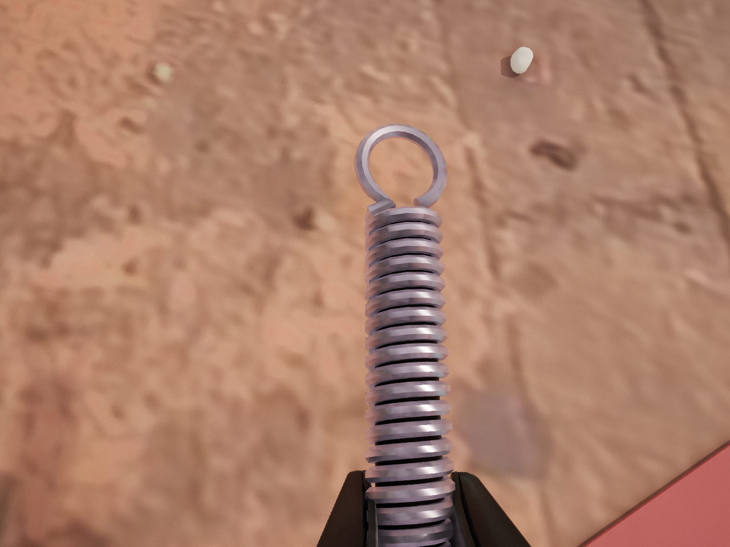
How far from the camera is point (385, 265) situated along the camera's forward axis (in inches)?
3.36

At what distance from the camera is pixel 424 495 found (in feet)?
0.244

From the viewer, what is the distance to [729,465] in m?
0.190

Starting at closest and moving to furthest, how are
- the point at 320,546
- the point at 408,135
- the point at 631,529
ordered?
the point at 320,546 < the point at 408,135 < the point at 631,529

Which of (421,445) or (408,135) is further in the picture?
(408,135)

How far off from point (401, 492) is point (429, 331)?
2.3cm

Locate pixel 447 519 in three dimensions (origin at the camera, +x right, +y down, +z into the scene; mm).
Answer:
(12, 35, 78)

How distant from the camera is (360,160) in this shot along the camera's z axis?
94 millimetres

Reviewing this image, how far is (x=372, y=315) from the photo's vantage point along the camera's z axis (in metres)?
0.088

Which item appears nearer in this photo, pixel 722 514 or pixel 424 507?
pixel 424 507

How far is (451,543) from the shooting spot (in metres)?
0.075

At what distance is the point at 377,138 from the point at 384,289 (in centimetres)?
2.9

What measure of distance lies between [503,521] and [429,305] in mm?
32

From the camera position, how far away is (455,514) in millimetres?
75

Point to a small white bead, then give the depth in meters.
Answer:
[524, 57], 0.230 meters

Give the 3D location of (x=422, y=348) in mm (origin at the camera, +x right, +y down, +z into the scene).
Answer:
(8, 11, 81)

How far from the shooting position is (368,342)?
0.278 ft
